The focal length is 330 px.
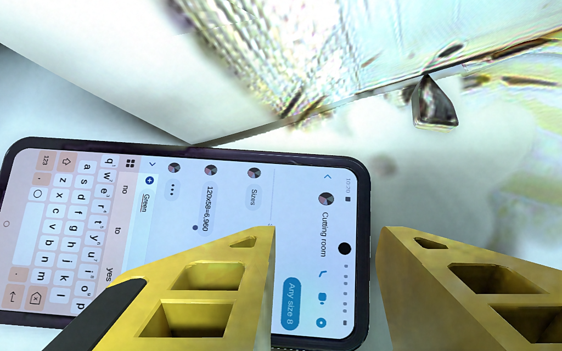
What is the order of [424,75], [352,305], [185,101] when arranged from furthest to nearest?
[424,75], [352,305], [185,101]

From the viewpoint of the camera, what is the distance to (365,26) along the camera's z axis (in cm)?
9.9

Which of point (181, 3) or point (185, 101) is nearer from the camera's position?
point (181, 3)

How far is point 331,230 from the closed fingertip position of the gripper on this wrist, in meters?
0.051

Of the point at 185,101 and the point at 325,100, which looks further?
the point at 325,100

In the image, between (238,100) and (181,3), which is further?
(238,100)

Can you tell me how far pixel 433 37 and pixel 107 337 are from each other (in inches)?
5.07

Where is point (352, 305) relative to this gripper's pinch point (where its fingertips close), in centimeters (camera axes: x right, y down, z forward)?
(1.6, 3.4, 4.4)

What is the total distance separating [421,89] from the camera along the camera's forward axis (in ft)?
0.488

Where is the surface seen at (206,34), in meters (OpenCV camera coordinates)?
(-0.018, -0.035, 0.080)

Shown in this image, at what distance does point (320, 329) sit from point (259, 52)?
0.102 metres

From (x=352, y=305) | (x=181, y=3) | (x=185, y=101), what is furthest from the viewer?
(x=352, y=305)

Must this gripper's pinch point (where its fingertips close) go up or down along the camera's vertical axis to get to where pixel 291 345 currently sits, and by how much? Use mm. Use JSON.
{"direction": "down", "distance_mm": 48}

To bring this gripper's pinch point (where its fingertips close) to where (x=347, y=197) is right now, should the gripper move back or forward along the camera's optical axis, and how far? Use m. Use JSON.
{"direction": "forward", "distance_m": 0.053}

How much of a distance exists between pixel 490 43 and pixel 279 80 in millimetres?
91

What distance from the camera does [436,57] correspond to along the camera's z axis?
132 millimetres

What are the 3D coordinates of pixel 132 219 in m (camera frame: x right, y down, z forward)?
(-0.062, 0.018, 0.138)

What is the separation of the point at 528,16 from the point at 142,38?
135 mm

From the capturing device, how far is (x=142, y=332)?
0.043 meters

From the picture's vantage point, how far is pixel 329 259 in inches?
5.22

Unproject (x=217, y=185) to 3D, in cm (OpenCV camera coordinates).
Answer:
(-2.7, 0.4, 14.1)

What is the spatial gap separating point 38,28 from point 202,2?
3.2 centimetres

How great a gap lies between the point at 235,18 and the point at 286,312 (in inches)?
4.11

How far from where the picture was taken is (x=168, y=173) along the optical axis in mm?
142

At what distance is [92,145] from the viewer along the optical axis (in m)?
0.146

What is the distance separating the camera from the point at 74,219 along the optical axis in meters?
0.139

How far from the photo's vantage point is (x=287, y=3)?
0.261ft
